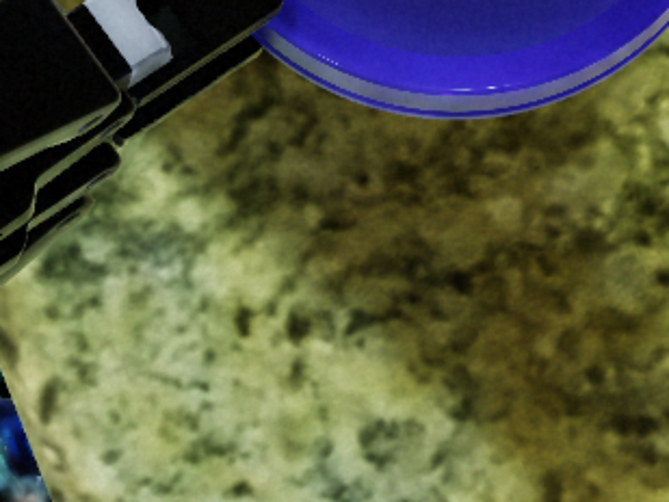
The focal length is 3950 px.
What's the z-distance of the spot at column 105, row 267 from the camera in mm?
899

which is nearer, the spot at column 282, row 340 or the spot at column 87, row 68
spot at column 87, row 68

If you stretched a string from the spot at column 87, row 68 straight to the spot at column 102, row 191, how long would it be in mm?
180

